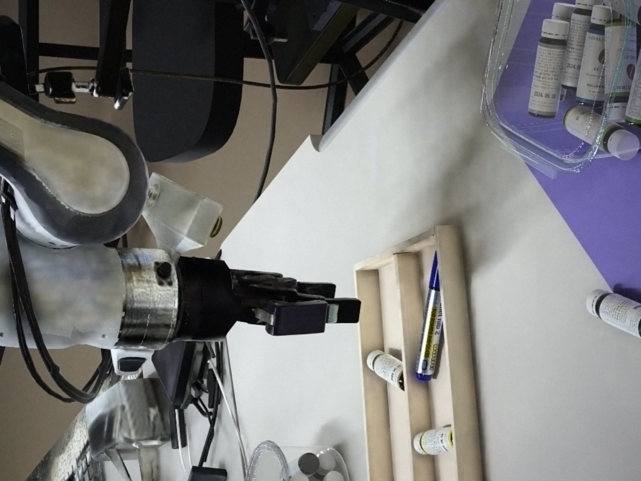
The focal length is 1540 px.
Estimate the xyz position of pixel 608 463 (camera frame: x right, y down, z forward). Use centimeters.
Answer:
(22.7, 17.5, 120.9)

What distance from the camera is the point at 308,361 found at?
1736 millimetres

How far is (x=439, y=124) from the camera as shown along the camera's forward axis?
1.468m

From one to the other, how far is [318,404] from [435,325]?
308 mm

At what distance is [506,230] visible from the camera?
1355 mm

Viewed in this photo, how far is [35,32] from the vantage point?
3086mm

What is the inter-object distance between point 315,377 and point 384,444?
19.6 cm

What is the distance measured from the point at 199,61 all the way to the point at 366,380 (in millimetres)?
1344

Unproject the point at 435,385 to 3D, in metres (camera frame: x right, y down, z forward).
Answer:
(0.109, 0.138, 1.463)

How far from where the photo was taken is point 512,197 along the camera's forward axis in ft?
4.418

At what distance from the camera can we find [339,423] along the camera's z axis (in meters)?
1.658

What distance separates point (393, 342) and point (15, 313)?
1.457 ft

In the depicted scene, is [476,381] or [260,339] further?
[260,339]

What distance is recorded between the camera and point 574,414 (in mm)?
1253

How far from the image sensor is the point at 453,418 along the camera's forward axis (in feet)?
4.524

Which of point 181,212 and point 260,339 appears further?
point 260,339
